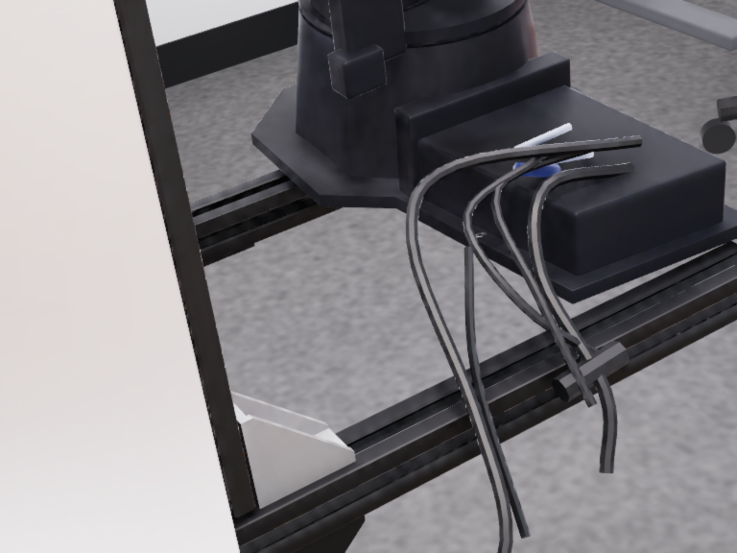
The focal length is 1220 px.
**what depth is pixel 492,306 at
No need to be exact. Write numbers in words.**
one hundred seventy-eight centimetres

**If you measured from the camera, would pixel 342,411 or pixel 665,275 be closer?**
pixel 665,275

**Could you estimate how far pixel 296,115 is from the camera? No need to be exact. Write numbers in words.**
fifty-seven centimetres

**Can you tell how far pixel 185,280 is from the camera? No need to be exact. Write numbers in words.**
thirty-two centimetres

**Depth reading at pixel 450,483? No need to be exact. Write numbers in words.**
one hundred forty-eight centimetres

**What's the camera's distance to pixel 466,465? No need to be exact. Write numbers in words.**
one hundred fifty centimetres

